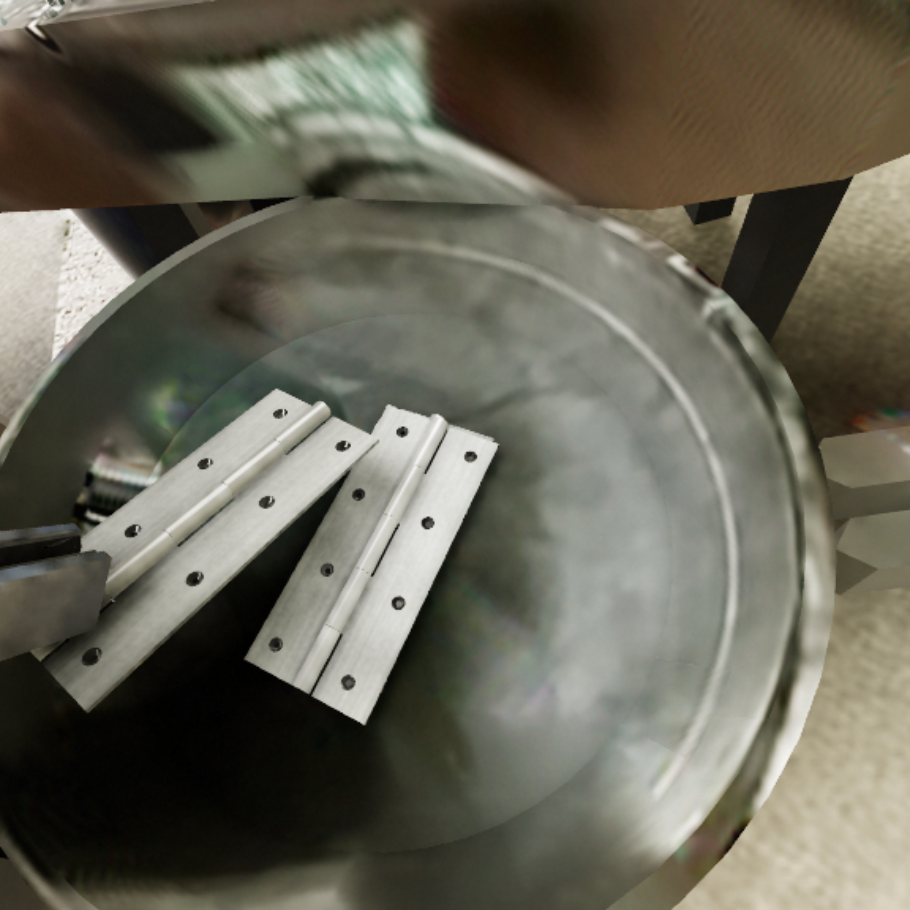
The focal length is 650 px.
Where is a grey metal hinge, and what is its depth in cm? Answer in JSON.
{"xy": [136, 566], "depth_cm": 20.9}
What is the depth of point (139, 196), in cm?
33.3
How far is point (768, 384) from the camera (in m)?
0.219
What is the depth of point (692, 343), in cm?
25.2
